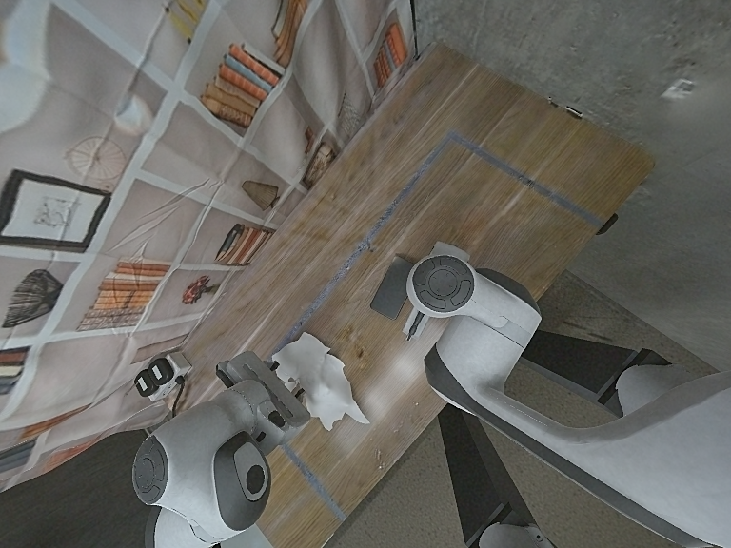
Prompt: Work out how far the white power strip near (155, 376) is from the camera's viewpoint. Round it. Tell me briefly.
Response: 0.77 m or so.

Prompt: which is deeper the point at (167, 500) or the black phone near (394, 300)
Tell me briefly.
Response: the black phone near (394, 300)

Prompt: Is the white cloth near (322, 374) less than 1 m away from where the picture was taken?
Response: yep

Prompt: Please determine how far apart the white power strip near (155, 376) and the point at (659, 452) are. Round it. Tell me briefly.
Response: About 1.05 m.

